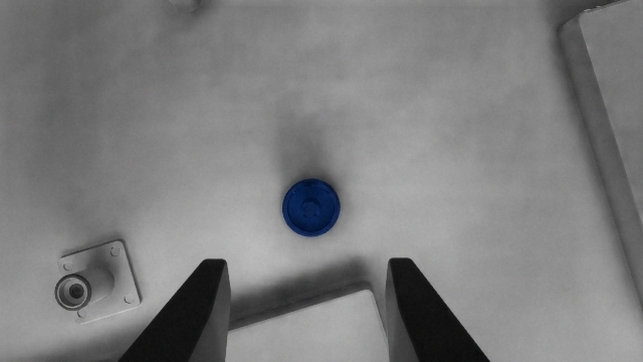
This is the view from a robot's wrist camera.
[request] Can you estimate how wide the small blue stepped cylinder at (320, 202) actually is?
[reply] 1.3cm wide.
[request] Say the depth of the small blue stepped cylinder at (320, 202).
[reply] Depth: 13.4cm.
